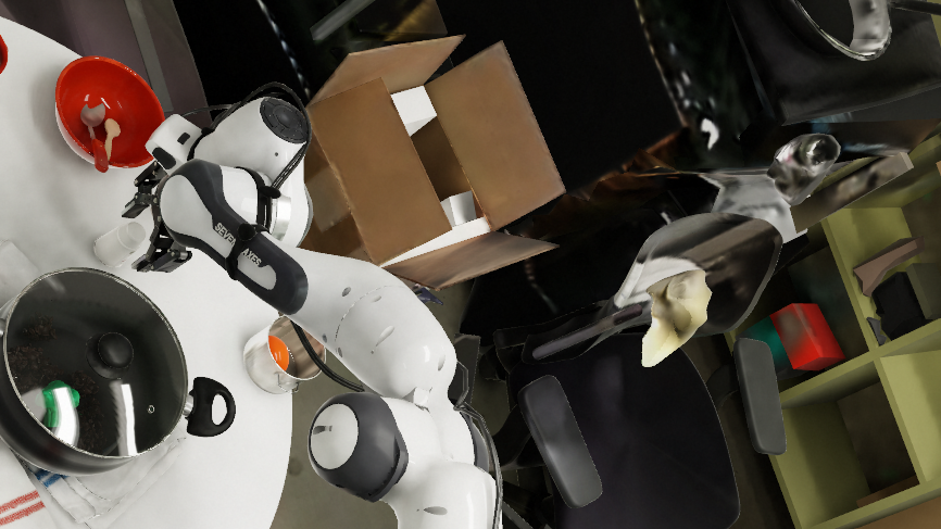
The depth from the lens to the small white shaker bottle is 2.4 m.
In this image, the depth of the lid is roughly 2.2 m.
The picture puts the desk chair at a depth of 3.4 m.
